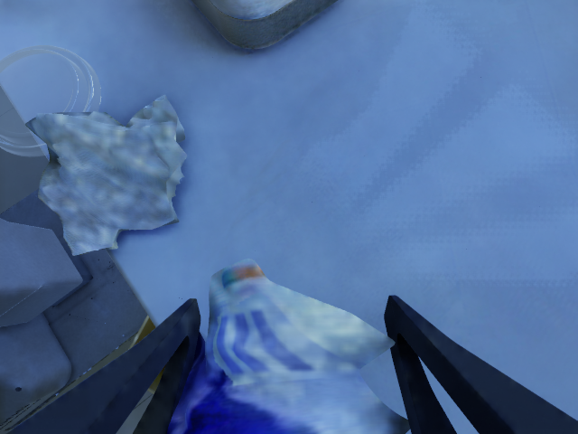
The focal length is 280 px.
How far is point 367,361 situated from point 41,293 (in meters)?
0.742

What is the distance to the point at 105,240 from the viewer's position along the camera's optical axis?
18.0 cm

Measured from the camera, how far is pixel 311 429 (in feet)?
0.299

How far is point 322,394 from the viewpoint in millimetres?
100

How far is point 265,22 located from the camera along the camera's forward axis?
0.631 ft

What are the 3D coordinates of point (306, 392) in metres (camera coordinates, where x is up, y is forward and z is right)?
(-0.061, 0.098, 0.006)

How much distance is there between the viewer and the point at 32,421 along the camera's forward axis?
6.1 cm

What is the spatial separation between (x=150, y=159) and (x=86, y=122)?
47 mm

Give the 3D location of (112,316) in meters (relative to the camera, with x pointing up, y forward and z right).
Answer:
(-0.255, 0.725, -0.454)

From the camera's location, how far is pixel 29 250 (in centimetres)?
59.0

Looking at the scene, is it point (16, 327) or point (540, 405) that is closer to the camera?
point (540, 405)

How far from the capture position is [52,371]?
65.1 cm

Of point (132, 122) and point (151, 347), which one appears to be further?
point (132, 122)

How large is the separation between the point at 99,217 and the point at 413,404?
19.6 cm

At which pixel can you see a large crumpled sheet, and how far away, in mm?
(108, 190), 180 mm

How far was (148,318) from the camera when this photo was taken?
653 mm

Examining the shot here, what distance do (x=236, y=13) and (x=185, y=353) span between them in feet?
0.664

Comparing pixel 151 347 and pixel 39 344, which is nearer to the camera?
pixel 151 347
